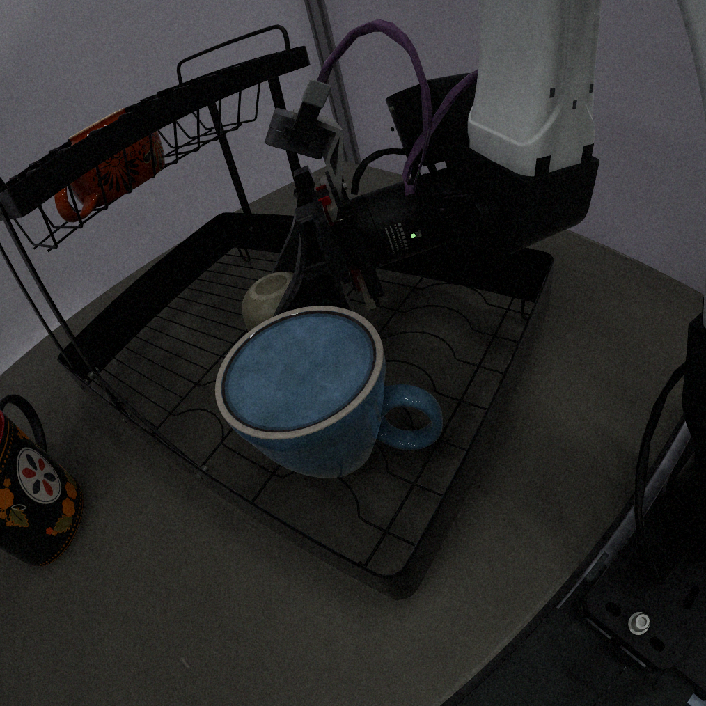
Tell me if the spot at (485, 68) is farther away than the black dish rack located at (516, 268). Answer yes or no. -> no
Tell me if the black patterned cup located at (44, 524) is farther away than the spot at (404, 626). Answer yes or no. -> yes
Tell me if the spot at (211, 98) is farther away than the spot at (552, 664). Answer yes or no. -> yes
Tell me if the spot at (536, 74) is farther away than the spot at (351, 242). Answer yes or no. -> no
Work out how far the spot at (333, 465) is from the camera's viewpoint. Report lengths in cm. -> 22.4 cm
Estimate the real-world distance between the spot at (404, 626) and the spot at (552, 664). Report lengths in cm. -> 9.1 cm
